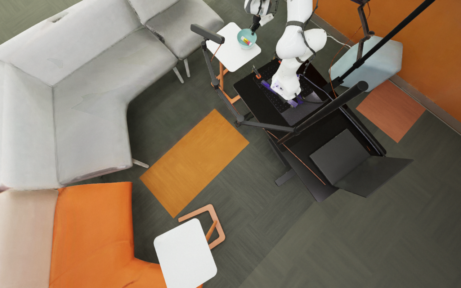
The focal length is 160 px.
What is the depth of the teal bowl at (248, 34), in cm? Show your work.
Real size ≈ 18.0 cm
Edges: (246, 28), (246, 48)
Size in the image = 48 - 28 = 20 px
Distance = focal length * real size / size in the image = 160 * 18.0 / 20 = 144.0 cm
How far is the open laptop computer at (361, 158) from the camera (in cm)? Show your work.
Real size ≈ 40.2 cm
Edges: (340, 132), (382, 185)
Size in the image = sqrt((382 - 340)^2 + (185 - 132)^2) = 68 px
Distance = focal length * real size / size in the image = 160 * 40.2 / 68 = 94.6 cm
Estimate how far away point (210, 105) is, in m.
2.03
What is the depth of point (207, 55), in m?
0.82
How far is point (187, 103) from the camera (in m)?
2.04
